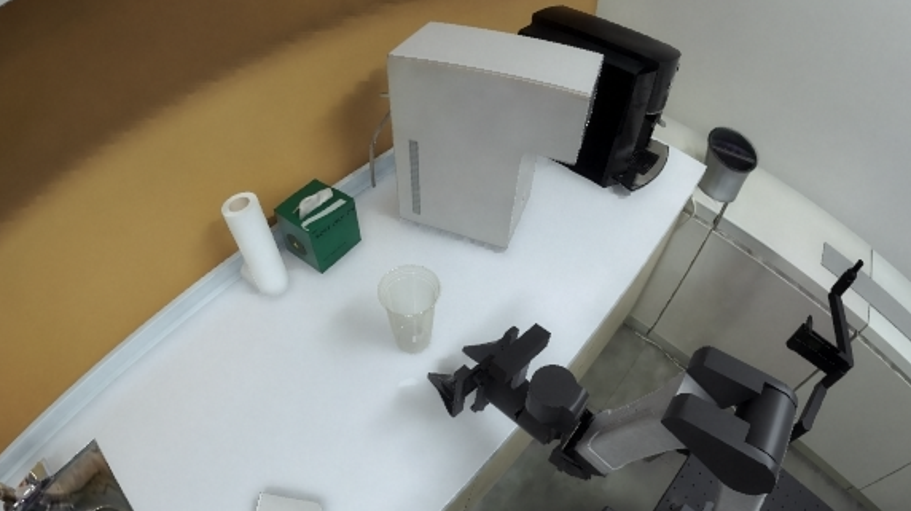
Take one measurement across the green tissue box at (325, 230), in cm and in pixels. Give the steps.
Actual size ≈ 15.5 cm
Opposite edges: (294, 194), (345, 253)
Size in pixels = √((345 - 294)² + (253 - 194)²) = 78 px
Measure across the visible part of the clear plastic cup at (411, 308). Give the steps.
Actual size ≈ 7.5 cm
Opposite edges: (385, 308), (434, 308)
Size in pixels = 434 - 385 = 49 px
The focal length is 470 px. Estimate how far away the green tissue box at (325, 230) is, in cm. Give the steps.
Depth = focal length · actual size / size in pixels = 470 · 15.5 / 78 = 93.4 cm
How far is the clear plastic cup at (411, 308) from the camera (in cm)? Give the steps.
Depth = focal length · actual size / size in pixels = 470 · 7.5 / 49 = 71.9 cm
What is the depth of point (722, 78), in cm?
121.7
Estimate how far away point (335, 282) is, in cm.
89.0
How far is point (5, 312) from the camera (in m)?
0.550
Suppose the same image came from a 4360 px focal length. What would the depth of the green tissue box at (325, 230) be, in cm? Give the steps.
Depth = focal length · actual size / size in pixels = 4360 · 15.5 / 78 = 866.4 cm
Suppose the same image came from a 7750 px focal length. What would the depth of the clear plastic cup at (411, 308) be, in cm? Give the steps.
Depth = focal length · actual size / size in pixels = 7750 · 7.5 / 49 = 1186.2 cm
